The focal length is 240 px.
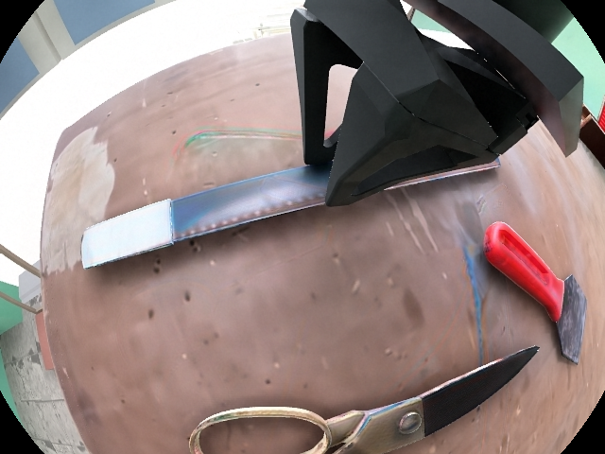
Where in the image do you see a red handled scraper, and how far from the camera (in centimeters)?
(521,259), 11.0 centimeters

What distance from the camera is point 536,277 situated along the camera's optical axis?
101 millimetres

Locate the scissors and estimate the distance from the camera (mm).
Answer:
(433, 412), 78 mm

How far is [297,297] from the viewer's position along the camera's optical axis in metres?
0.112

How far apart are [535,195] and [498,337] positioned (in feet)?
0.485

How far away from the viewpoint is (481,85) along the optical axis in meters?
0.052

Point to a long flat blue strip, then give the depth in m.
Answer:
(226,210), 0.115 m

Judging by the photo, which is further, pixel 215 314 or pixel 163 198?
pixel 163 198

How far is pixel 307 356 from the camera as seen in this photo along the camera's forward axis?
0.333 ft

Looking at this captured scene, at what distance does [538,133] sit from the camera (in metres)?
0.188

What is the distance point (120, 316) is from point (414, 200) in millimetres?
190

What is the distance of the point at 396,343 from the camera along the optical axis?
4.11 inches

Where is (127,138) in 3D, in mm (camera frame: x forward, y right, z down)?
(148, -144, -72)

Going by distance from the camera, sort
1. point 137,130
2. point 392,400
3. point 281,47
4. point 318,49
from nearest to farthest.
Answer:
point 318,49 < point 392,400 < point 137,130 < point 281,47

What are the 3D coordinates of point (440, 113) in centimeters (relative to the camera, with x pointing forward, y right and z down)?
(3.8, 2.8, -2.3)

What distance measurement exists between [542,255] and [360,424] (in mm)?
193

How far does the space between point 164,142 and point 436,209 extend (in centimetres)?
19.2

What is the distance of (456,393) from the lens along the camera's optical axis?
0.081m

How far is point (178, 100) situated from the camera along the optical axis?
16.3cm
